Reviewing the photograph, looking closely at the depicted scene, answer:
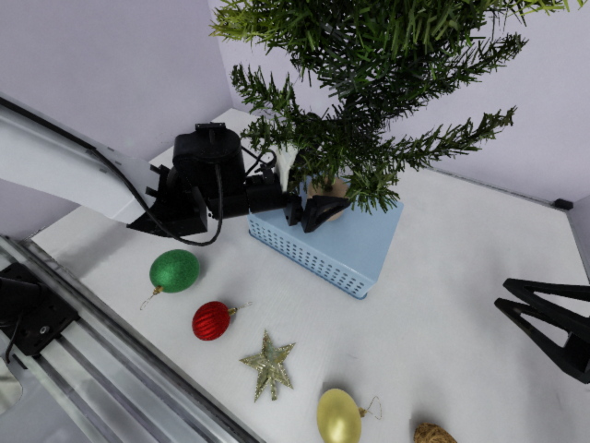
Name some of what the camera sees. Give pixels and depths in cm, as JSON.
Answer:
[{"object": "red ball ornament", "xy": [204, 318], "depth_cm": 28.2}, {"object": "gold ball ornament", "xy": [336, 417], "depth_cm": 22.4}, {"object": "gold star tree topper", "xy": [271, 365], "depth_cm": 28.9}, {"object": "green glitter ball ornament", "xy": [165, 269], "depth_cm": 30.4}]

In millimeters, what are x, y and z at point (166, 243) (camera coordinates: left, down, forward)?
(292, 49, 414)

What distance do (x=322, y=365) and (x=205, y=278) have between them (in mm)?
267

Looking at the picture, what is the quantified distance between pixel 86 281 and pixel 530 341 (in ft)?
2.735

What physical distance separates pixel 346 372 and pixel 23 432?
46.2 cm

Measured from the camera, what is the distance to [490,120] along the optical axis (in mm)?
115

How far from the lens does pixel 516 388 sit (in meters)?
0.283

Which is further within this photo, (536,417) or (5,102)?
(536,417)

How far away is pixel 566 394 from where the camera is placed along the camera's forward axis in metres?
0.280

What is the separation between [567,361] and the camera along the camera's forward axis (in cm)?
19.3

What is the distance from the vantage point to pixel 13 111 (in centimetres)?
13.5

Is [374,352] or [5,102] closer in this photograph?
[5,102]

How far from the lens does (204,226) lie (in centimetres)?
24.5

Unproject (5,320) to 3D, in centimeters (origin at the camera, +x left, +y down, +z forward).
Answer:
(46.8, 16.0, 29.6)

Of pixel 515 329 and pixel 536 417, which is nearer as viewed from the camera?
pixel 536 417

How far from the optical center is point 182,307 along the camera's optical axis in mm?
341

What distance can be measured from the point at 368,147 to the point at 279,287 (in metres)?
0.291

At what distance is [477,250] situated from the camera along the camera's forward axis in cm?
41.2
